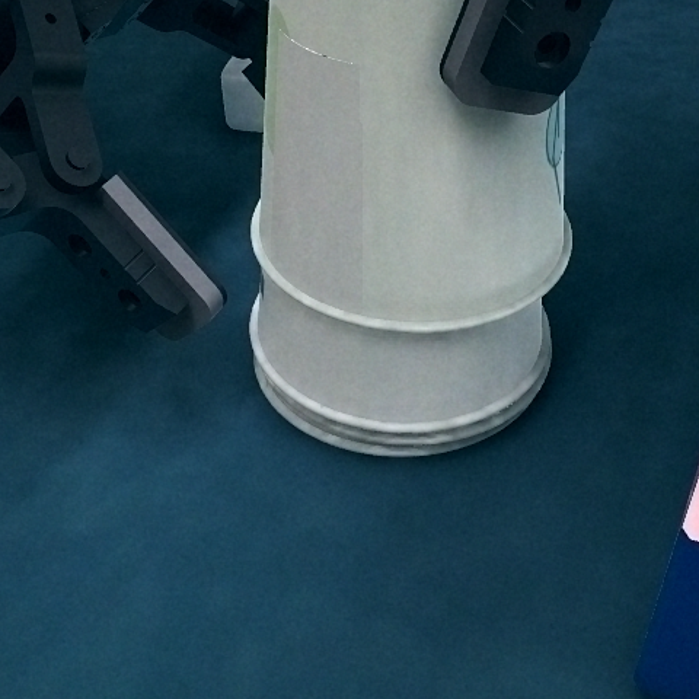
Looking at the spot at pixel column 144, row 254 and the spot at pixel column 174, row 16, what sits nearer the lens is the spot at pixel column 144, row 254.
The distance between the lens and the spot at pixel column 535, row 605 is 22 centimeters.
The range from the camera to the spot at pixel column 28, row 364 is 27 centimeters.
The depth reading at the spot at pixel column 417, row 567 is 22 centimeters.
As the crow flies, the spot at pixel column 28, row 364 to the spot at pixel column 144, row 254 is 6 centimeters.
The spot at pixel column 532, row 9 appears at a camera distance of 17 centimeters.
